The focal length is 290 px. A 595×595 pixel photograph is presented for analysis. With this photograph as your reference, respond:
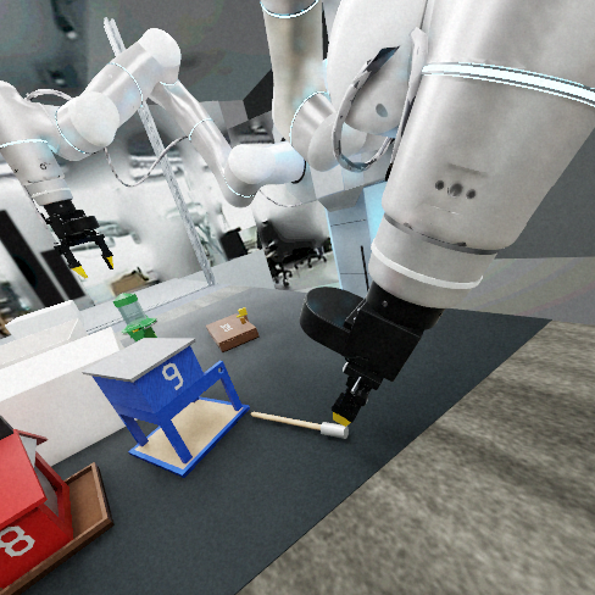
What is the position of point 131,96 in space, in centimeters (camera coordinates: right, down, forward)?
(-44.8, -50.4, 91.1)

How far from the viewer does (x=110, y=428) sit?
52.1cm

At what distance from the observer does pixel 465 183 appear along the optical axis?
0.18 metres

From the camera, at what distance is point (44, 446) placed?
0.47 metres

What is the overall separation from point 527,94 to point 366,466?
0.34 metres

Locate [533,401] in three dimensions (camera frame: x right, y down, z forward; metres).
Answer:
(0.304, 0.142, 0.350)

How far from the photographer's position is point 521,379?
39.4 centimetres

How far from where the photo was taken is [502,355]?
0.46m

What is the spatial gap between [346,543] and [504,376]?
1.092ft

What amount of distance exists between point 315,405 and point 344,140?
0.58 meters

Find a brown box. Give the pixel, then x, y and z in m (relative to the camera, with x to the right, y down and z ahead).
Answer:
[226,335], at (-0.201, 0.129, 0.805)

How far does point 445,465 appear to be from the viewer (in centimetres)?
29.1

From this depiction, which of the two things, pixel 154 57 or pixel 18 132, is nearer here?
pixel 18 132

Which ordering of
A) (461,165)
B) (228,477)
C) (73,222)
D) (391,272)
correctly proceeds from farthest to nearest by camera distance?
(73,222) > (228,477) > (391,272) > (461,165)

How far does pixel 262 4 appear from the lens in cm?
58.7

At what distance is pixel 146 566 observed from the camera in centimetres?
25.4

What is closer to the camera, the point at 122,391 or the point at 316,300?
the point at 316,300

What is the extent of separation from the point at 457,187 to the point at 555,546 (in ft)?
0.95
